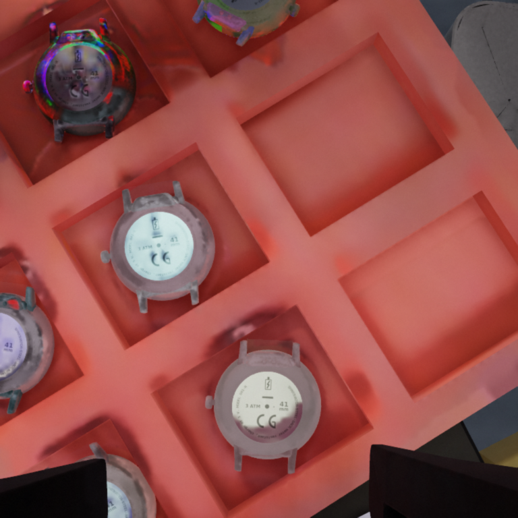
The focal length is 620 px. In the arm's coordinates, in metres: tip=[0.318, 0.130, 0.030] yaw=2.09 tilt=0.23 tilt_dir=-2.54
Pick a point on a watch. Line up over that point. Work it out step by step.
Watch: pixel (82, 95)
Going straight down, the gripper lands at: (252, 402)
Error right in the picture ≈ -0.069 m
Error up in the picture ≈ 0.123 m
Picture right, in the arm's axes = (cos(yaw), sin(yaw)) = (cos(2.09), sin(2.09)) = (-0.496, 0.868)
Picture up, in the arm's axes = (-sin(yaw), cos(yaw)) = (-0.868, -0.496)
Move = error right * picture right + error up * picture up = -0.069 * (-0.496, 0.868) + 0.123 * (-0.868, -0.496) = (-0.073, -0.121) m
New position = tip + move = (0.318, 0.130) + (-0.073, -0.121) = (0.245, 0.009) m
Distance to move = sqrt((-0.073)^2 + (-0.121)^2) = 0.141 m
Lined up already (within 0.02 m)? 0.141 >= 0.02, so no
